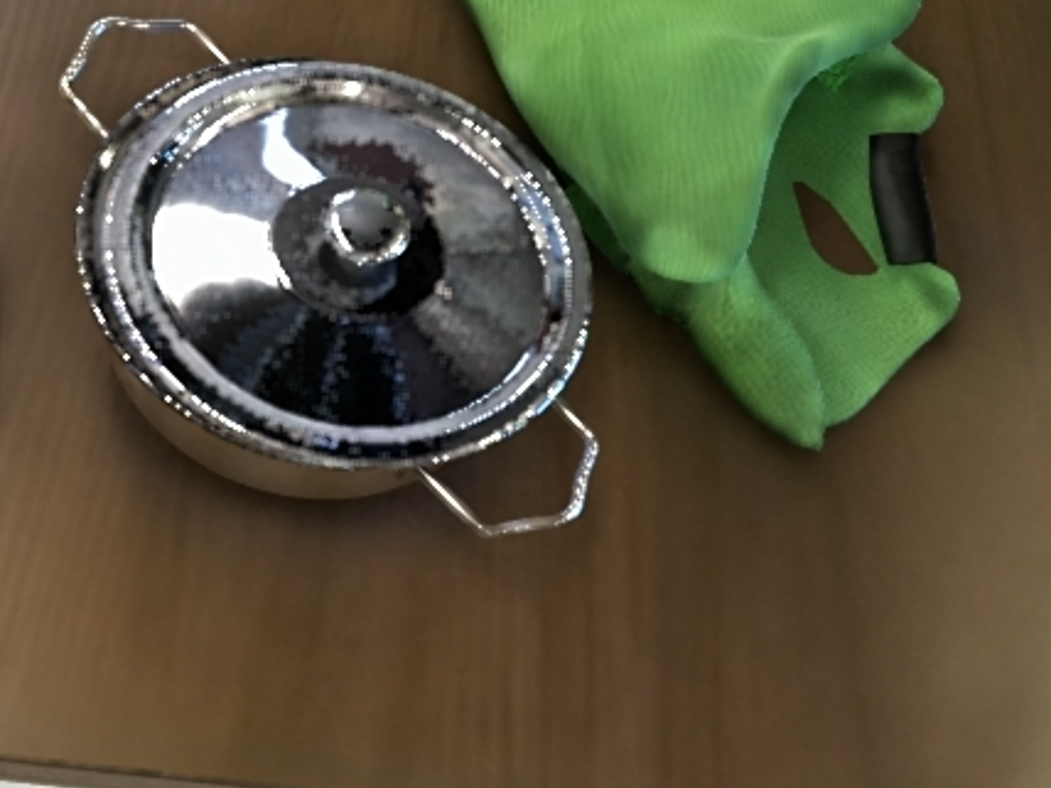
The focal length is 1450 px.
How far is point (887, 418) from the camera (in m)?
0.364
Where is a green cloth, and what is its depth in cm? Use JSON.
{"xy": [651, 87], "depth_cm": 35.1}
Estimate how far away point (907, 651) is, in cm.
33.4
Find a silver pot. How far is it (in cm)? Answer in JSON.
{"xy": [106, 160], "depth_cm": 28.6}
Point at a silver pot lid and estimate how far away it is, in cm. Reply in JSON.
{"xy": [406, 212], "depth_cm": 30.0}
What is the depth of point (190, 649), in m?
0.278
